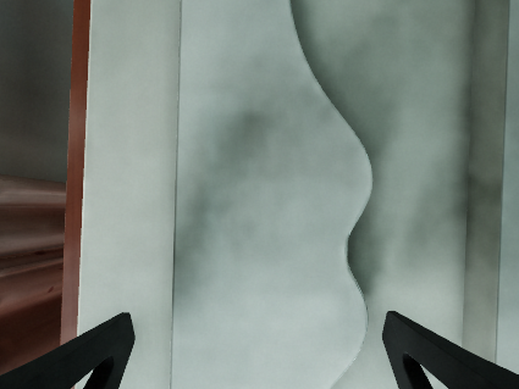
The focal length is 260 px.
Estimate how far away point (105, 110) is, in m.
0.125
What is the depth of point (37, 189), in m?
0.364
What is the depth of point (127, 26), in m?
0.125
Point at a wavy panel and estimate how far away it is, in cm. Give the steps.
Pixel: (299, 324)
Edge pixels: (174, 210), (359, 215)
Size in pixels = sqrt((359 - 174)**2 + (215 - 210)**2) = 185 px
True size ~ 7.5 cm
Distance from the camera = focal length * true size / size in pixels = 260 * 7.5 / 185 = 10.5 cm
